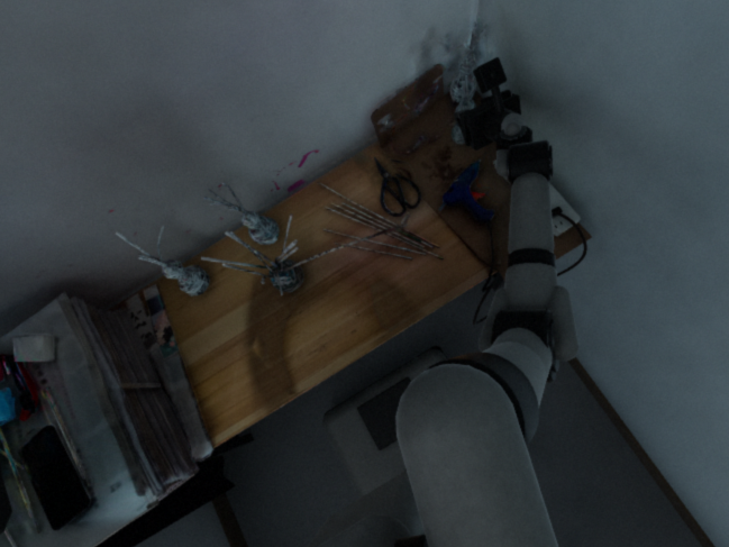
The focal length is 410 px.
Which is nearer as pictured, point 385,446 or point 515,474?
point 515,474

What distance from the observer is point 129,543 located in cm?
96.6

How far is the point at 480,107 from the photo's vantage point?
2.402ft

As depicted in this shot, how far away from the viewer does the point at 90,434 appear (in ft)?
2.351

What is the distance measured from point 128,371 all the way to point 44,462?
0.188 meters

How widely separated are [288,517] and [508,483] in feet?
4.900

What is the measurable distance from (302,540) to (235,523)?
0.834ft

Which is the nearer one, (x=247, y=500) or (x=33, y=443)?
(x=33, y=443)

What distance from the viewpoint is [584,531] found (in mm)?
1314

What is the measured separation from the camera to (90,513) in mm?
685

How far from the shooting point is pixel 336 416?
4.405 ft

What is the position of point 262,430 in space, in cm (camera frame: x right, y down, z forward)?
(-38.9, 59.9, 156.3)

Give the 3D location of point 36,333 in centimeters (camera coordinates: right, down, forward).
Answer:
(-61.2, 11.0, 77.1)

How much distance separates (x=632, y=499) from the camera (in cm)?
131.1

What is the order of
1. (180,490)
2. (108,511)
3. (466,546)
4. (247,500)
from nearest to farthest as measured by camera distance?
(466,546) < (108,511) < (180,490) < (247,500)

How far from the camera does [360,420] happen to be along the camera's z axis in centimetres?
132.4

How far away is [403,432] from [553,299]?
34.0cm
